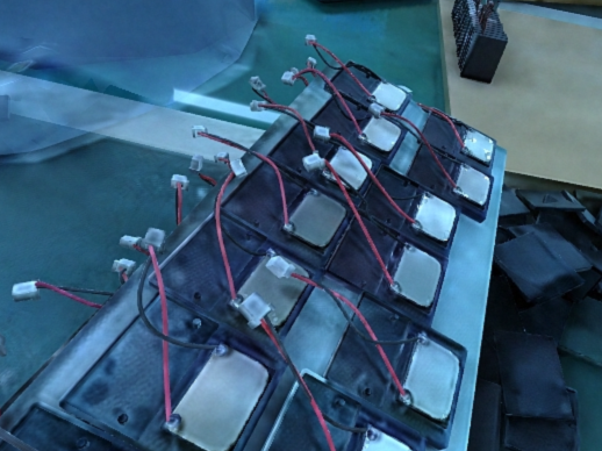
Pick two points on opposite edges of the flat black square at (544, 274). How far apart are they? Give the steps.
Actual size ≈ 3.1 cm
Edge pixels: (515, 238), (561, 295)
Size in pixels = √((561 − 515)² + (295 − 238)²) = 73 px
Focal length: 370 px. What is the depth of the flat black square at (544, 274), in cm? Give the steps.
Depth = focal length × actual size / size in pixels = 370 × 3.1 / 73 = 15.7 cm
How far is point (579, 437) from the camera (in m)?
0.131
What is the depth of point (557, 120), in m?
0.261
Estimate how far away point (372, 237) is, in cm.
10.6
